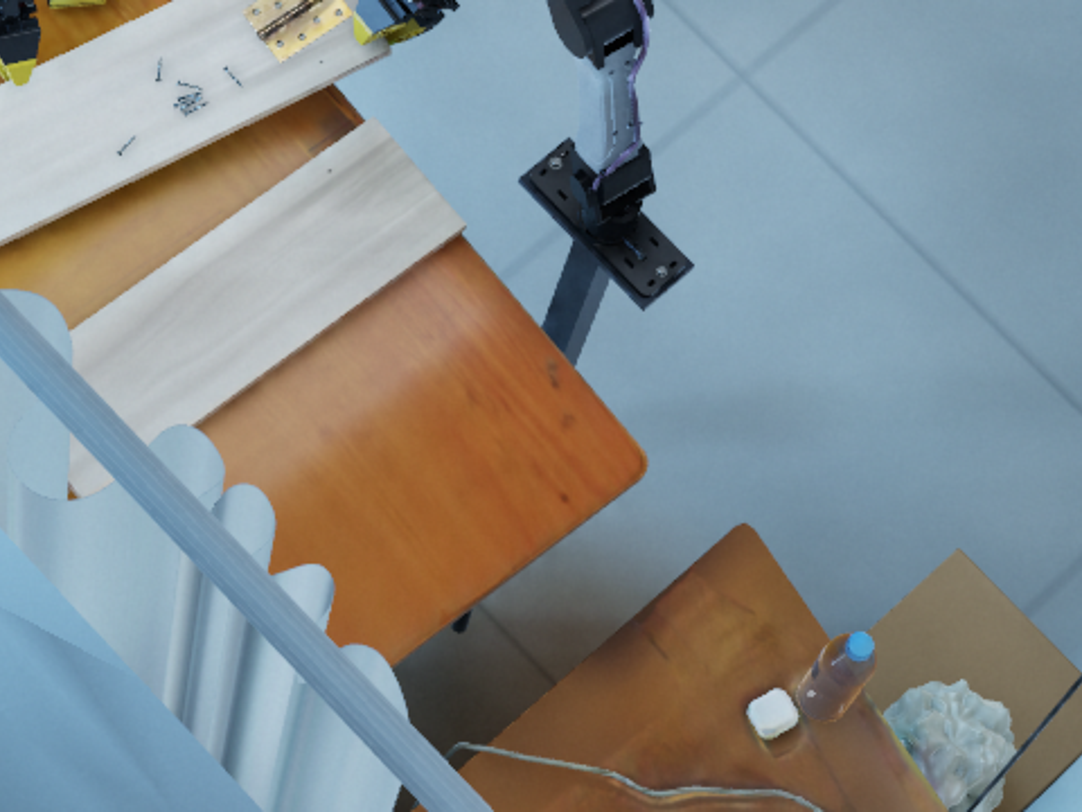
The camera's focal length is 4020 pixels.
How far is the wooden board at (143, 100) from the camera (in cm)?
480.2
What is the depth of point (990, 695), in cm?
489.1
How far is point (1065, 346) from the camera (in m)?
5.43
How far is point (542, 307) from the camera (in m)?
5.36
